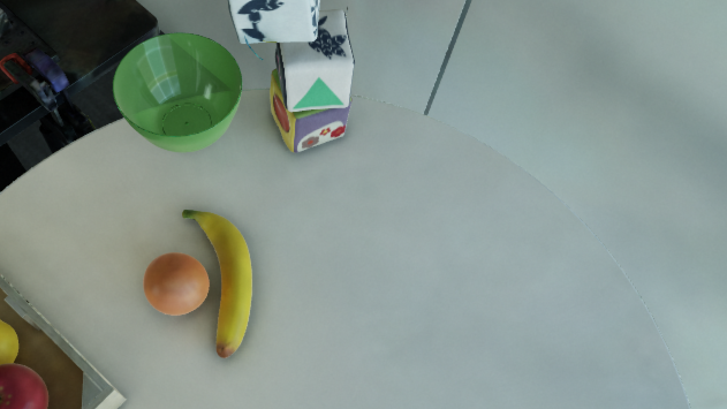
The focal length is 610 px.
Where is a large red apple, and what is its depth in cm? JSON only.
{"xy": [15, 407], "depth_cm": 58.7}
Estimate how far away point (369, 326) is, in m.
0.715
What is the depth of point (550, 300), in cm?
74.0
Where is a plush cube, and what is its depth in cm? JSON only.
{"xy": [318, 62], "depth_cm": 65.6}
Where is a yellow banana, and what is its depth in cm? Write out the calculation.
Location: (226, 254)
Opposite edges: (210, 212), (242, 339)
Size in the image = √((242 − 210)² + (339 − 212)²) = 131 px
Physical size ≈ 15.8 cm
Depth = focal length × physical size / size in the image = 610 × 15.8 / 131 = 73.6 cm
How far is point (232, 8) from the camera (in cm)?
57.1
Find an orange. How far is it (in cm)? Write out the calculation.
Location: (182, 279)
Opposite edges: (143, 283), (209, 283)
Size in the image = 209 − 143 = 66 px
Physical size ≈ 7.1 cm
Depth = focal length × physical size / size in the image = 610 × 7.1 / 66 = 65.6 cm
